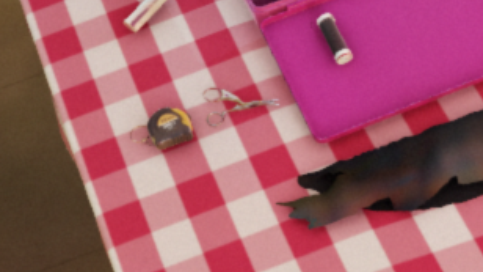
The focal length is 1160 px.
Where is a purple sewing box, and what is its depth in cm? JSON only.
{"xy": [457, 33], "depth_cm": 133.9}
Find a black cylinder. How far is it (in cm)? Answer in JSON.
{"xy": [330, 33], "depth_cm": 134.1}
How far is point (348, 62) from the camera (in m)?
1.341
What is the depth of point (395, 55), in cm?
133.6
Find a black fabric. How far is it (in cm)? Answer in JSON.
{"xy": [468, 170], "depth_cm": 122.5}
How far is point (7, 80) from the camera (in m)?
2.441
